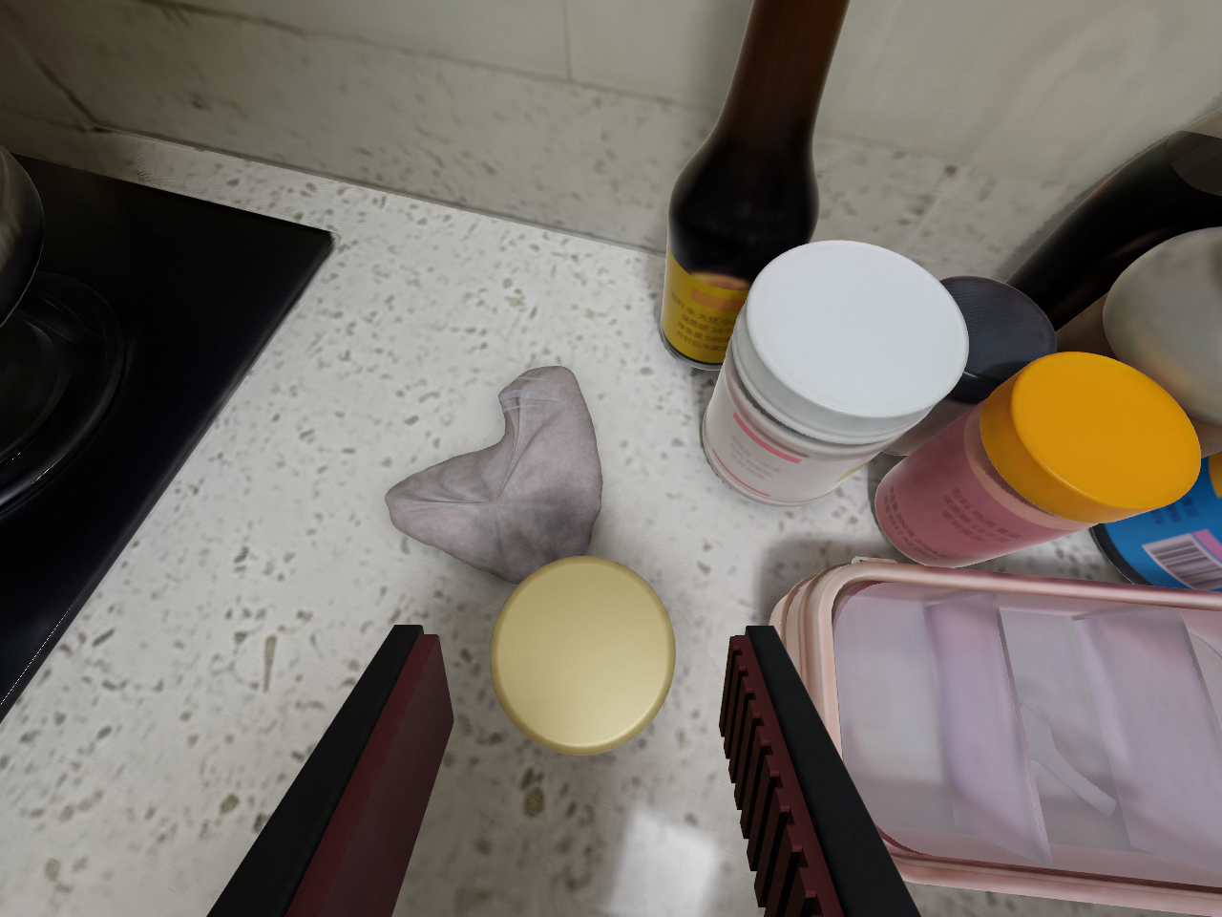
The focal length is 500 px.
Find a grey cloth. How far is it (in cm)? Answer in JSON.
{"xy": [534, 522], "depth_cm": 27.0}
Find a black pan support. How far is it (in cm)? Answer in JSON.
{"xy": [83, 336], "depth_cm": 32.1}
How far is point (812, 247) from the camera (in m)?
0.224
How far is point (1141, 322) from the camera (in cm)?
19.6
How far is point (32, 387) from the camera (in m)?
0.308
